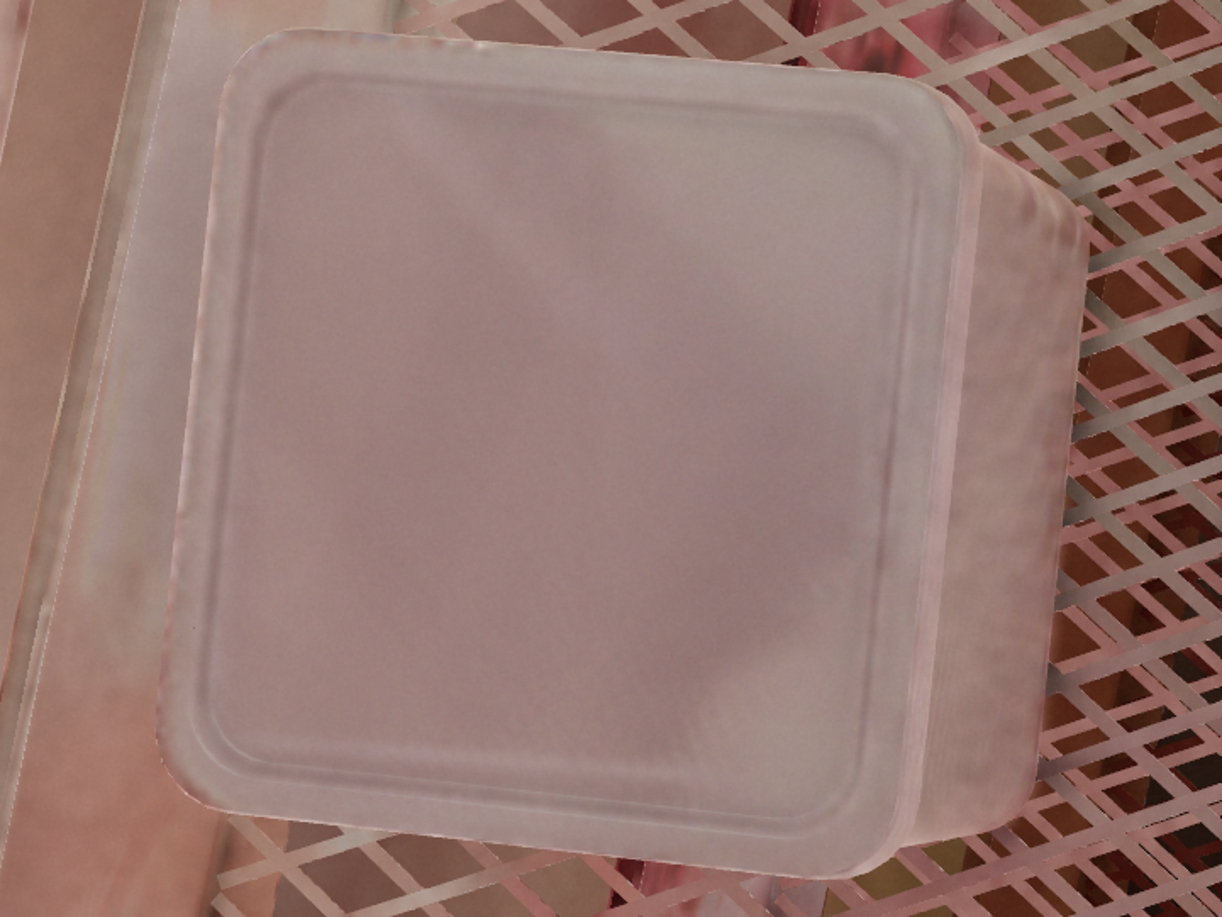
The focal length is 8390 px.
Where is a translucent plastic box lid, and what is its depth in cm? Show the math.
Pixel: (482, 282)
Opposite edges: (528, 847), (610, 50)
Apparent span = √((610 - 528)² + (847 - 50)²) = 801 px
True span ≈ 10.0 cm
Distance from the camera = focal length × true span / apparent span = 8390 × 10.0 / 801 = 104.7 cm
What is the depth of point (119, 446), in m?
1.092
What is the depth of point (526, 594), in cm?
104.5
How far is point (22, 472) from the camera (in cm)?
120.9
